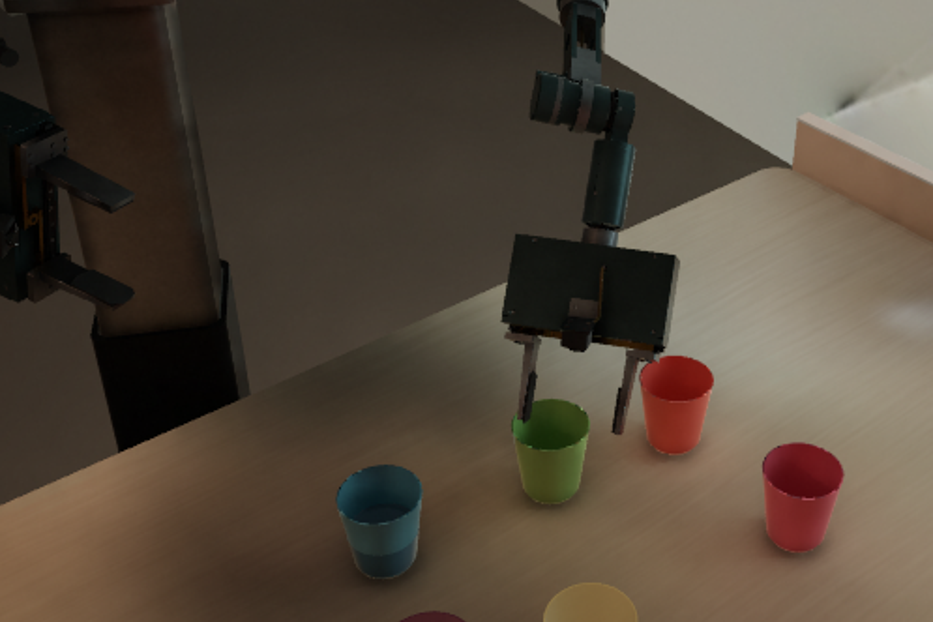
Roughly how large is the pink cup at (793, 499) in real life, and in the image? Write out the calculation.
Real size ≈ 10.2 cm
Opposite edges: (777, 546), (812, 444)
Apparent size = sqrt((812 - 777)^2 + (546 - 444)^2) = 108 px
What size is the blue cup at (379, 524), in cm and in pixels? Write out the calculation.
Real size ≈ 10.2 cm
Opposite edges: (379, 464), (379, 578)
Apparent size = 578 - 464 = 114 px
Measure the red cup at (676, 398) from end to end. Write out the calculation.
Real size ≈ 10.3 cm
Opposite edges: (676, 355), (676, 455)
Apparent size = 455 - 355 = 100 px
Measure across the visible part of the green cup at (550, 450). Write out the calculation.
Real size ≈ 10.2 cm
Opposite edges: (550, 399), (550, 503)
Apparent size = 503 - 399 = 104 px
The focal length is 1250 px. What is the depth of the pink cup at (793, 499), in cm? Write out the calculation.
Depth = focal length * real size / apparent size = 1250 * 10.2 / 108 = 118.1 cm
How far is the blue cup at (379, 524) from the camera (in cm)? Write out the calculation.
Depth = focal length * real size / apparent size = 1250 * 10.2 / 114 = 111.8 cm
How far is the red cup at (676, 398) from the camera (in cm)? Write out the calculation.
Depth = focal length * real size / apparent size = 1250 * 10.3 / 100 = 128.8 cm
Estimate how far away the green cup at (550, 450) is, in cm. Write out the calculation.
Depth = focal length * real size / apparent size = 1250 * 10.2 / 104 = 122.6 cm
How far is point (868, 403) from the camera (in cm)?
139.6
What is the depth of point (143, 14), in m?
1.193
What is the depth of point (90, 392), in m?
2.496
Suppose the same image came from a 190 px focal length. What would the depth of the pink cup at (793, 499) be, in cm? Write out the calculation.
Depth = focal length * real size / apparent size = 190 * 10.2 / 108 = 17.9 cm
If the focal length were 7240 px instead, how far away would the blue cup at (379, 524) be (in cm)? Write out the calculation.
Depth = focal length * real size / apparent size = 7240 * 10.2 / 114 = 647.8 cm
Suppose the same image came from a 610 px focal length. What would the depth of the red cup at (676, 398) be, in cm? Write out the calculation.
Depth = focal length * real size / apparent size = 610 * 10.3 / 100 = 62.8 cm
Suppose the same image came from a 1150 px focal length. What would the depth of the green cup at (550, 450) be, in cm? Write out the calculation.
Depth = focal length * real size / apparent size = 1150 * 10.2 / 104 = 112.8 cm
